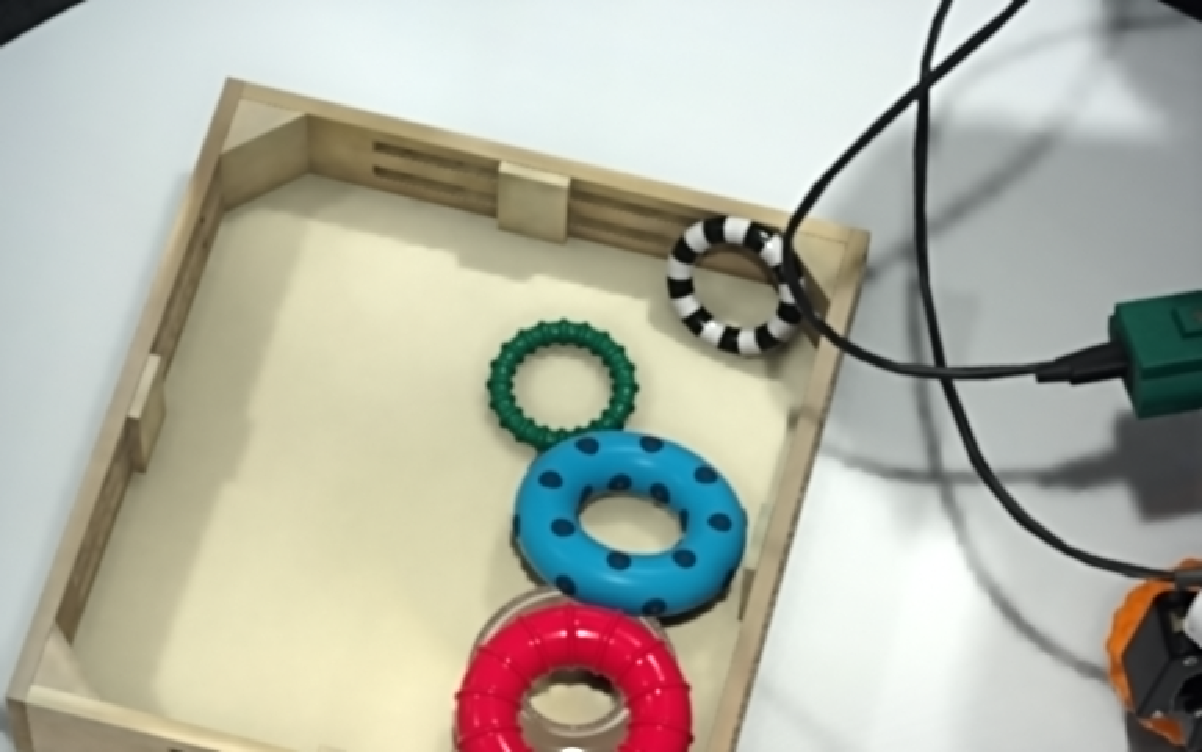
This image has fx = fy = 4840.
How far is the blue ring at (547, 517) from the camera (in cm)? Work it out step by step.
Real size ≈ 9.4 cm
Edge pixels: (516, 492), (744, 553)
Apparent size = √((744 - 516)² + (553 - 492)²) = 236 px
Depth = focal length · real size / apparent size = 4840 · 9.4 / 236 = 192.8 cm
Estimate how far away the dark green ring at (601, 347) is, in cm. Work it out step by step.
Real size ≈ 6.1 cm
Edge pixels: (490, 399), (631, 362)
Apparent size = √((631 - 490)² + (399 - 362)²) = 146 px
Depth = focal length · real size / apparent size = 4840 · 6.1 / 146 = 202.2 cm
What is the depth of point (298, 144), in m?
2.025
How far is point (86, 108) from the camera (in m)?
2.067
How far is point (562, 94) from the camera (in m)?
2.078
